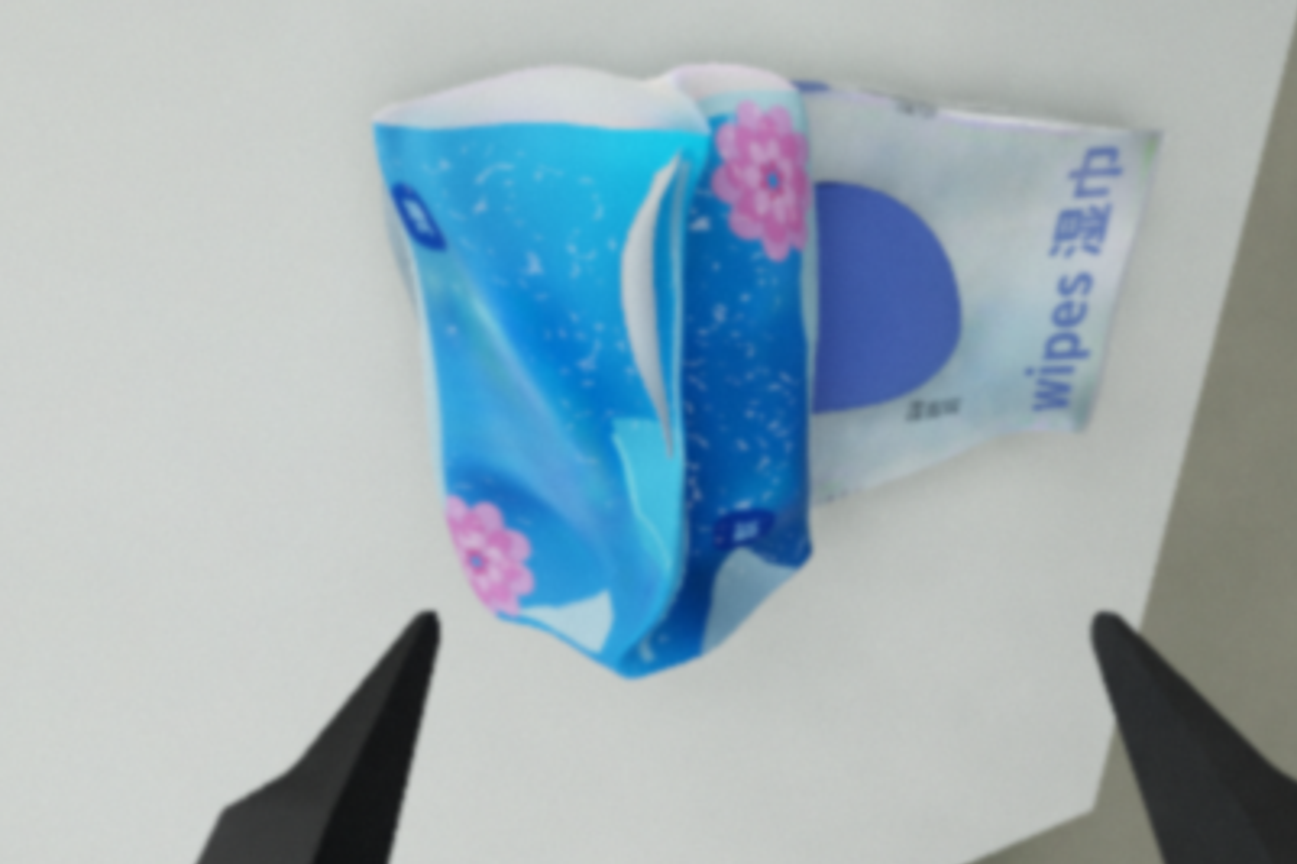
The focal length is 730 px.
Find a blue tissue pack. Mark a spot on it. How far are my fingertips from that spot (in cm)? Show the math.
Where the fingertips would meet: pixel (762, 560), depth: about 12.3 cm
Blue tissue pack: pixel (596, 208), depth: about 15.4 cm
Ahead = object depth - fingertip depth = 15.4 - 12.3 = 3.1 cm
Right of the fingertips: about -3.2 cm
Down from the fingertips: about -6.9 cm
Total distance = sqrt(ahead^2 + right^2 + down^2) = sqrt(3.1^2 + (-3.2)^2 + (-6.9)^2) = 8.2 cm
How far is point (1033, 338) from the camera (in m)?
0.249
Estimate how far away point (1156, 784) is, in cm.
9.8
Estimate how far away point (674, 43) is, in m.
0.187
